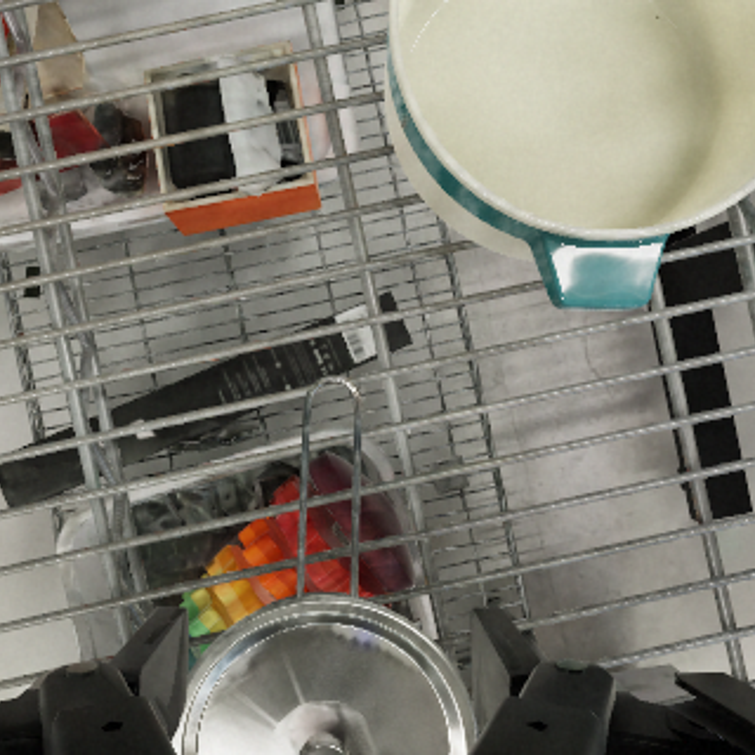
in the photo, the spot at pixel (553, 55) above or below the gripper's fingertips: Above
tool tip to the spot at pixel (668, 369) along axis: 10 cm
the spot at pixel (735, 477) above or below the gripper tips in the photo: Above
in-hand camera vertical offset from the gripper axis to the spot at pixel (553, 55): Up: 18 cm
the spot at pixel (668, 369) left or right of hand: Right
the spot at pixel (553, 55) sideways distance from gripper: Right: 8 cm
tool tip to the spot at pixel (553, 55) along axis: 9 cm
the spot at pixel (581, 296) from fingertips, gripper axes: Right: 7 cm, up: 8 cm, forward: 4 cm
